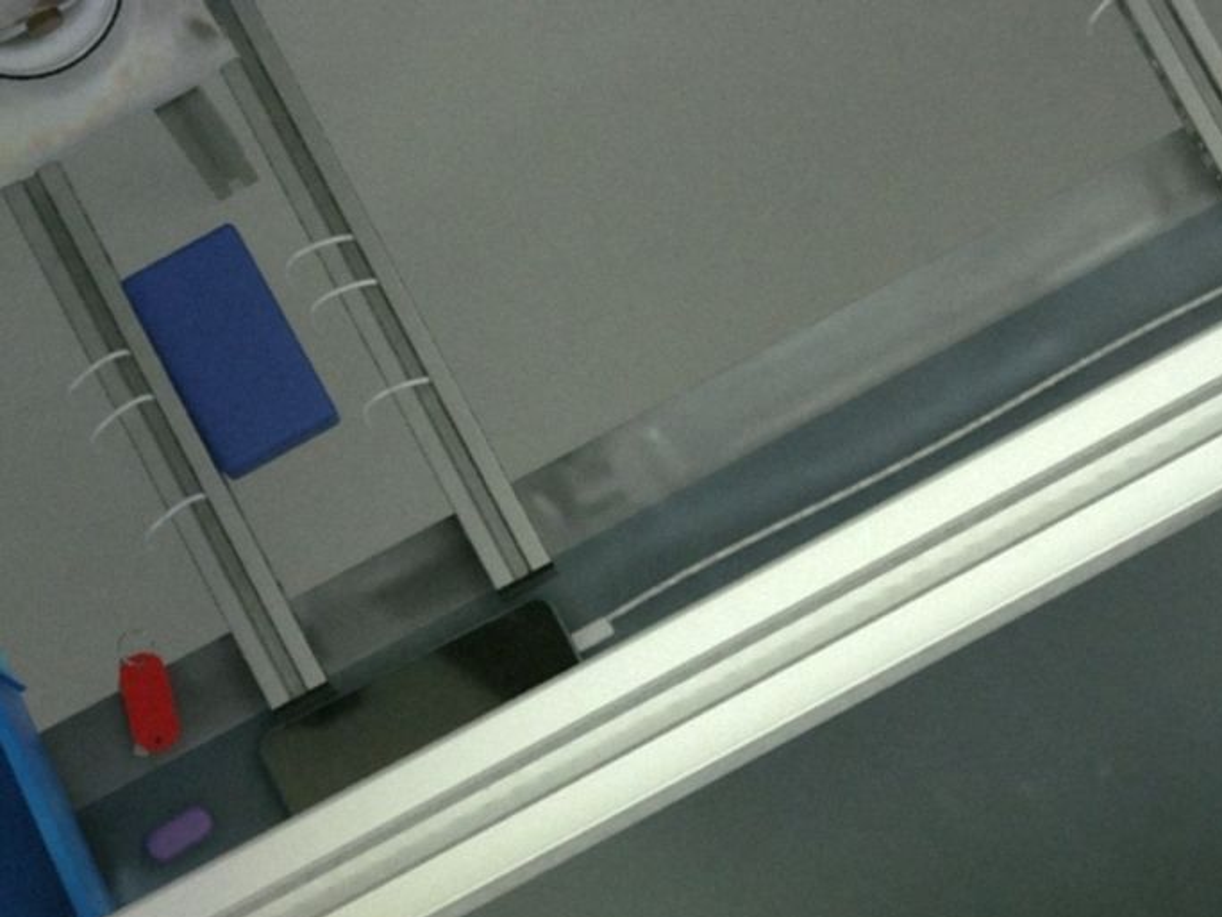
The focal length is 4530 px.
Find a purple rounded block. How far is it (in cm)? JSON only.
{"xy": [193, 823], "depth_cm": 215.6}
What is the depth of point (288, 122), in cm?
219.3
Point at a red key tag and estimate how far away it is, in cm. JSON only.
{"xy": [145, 714], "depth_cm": 216.7}
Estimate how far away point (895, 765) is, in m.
2.17
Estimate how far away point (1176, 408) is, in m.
1.20
